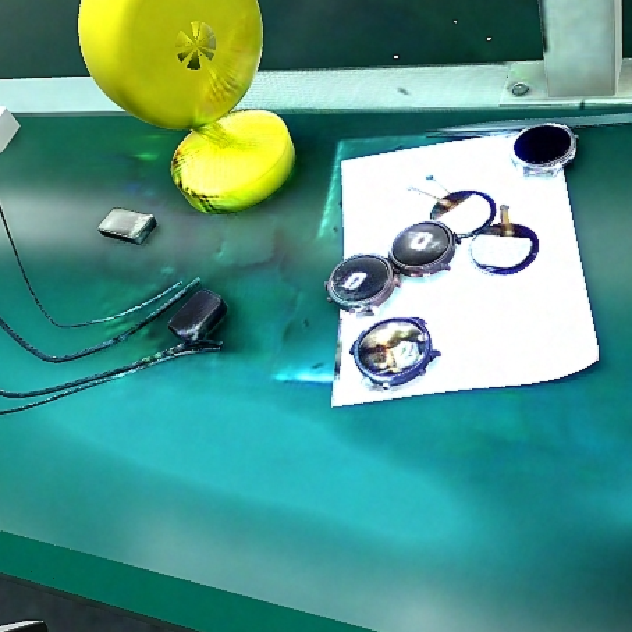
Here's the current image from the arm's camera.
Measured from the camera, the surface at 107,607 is 42.2 centimeters away.
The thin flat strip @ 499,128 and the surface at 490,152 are 2.1 centimeters apart.
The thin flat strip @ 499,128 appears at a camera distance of 52.7 centimeters.
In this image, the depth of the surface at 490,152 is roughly 51.9 centimeters.
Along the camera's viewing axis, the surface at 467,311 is 44.3 centimeters out.
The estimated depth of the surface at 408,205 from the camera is 51.4 centimeters.
